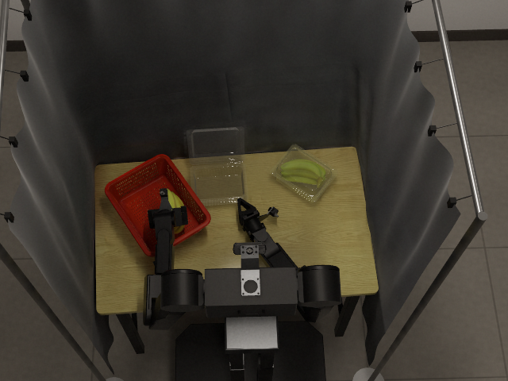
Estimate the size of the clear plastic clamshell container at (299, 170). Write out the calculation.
True size ≈ 21.0 cm
Edge pixels: (281, 158), (326, 188)
Size in the image = √((326 - 281)² + (188 - 158)²) = 54 px
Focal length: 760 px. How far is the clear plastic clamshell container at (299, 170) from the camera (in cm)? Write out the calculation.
Depth = focal length × true size / size in the image = 760 × 21.0 / 54 = 295.6 cm
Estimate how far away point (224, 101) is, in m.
2.666
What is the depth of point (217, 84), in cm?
258.1
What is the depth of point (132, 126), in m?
2.751
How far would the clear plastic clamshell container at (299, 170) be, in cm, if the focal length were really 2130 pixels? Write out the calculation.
Depth = focal length × true size / size in the image = 2130 × 21.0 / 54 = 828.3 cm
